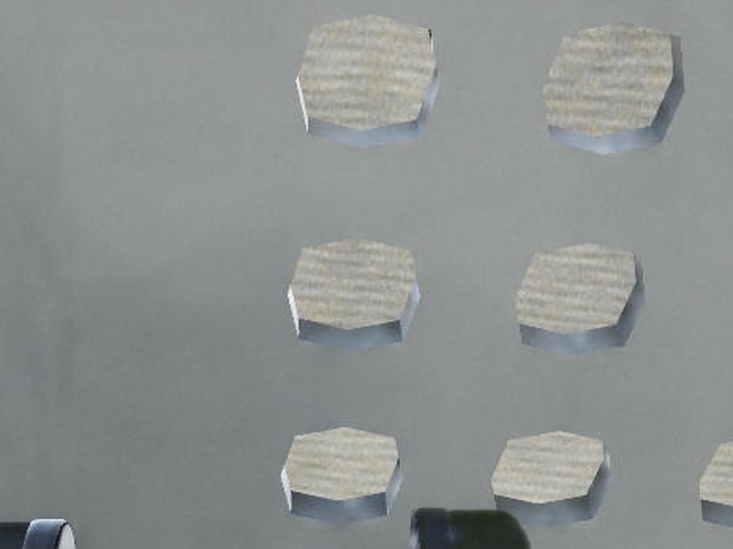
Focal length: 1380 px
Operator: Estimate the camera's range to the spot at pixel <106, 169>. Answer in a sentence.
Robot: I'd say 12.6 centimeters.
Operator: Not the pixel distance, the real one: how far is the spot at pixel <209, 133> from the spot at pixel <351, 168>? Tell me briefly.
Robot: Looks like 1.3 centimeters.
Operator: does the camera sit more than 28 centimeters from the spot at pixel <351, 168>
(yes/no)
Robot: no
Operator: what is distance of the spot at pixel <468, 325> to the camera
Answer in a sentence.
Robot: It's roughly 13.7 centimeters from the lens.
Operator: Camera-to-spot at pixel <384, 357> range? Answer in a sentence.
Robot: It's about 13.8 centimeters away.
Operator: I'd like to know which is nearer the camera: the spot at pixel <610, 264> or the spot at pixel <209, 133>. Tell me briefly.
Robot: the spot at pixel <209, 133>
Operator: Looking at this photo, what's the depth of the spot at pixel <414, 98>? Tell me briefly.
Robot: Somewhere near 59.5 centimeters.
